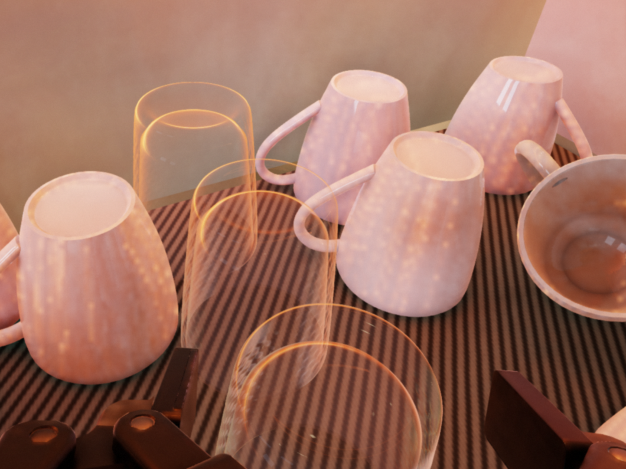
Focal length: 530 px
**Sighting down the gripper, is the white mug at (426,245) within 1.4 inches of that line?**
no

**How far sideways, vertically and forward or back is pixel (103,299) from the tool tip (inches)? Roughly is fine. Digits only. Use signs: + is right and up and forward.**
-4, 0, 2

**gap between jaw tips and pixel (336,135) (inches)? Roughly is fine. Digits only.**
8

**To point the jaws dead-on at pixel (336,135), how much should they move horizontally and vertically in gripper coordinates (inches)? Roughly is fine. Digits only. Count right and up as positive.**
1, 3

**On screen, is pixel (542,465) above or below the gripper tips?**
below

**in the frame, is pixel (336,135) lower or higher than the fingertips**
higher

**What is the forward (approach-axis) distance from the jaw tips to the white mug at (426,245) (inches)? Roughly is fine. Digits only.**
4

